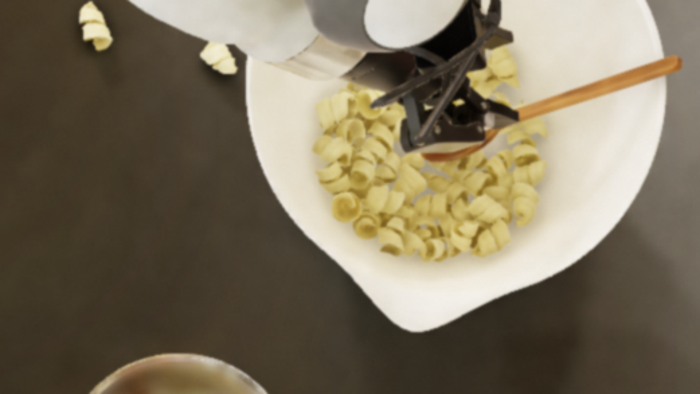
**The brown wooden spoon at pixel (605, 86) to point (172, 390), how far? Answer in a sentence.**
The straight-line distance between the brown wooden spoon at pixel (605, 86) and point (172, 390) is 0.36m.

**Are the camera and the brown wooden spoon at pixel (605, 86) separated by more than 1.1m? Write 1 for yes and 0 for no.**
1

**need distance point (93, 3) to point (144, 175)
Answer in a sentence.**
The distance separating point (93, 3) and point (144, 175) is roughly 0.14m.

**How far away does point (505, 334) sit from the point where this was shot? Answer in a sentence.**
From the viewpoint of this photo, point (505, 334) is 1.82m away.

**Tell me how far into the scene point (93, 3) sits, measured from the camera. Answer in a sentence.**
From the lens, point (93, 3) is about 1.88m away.

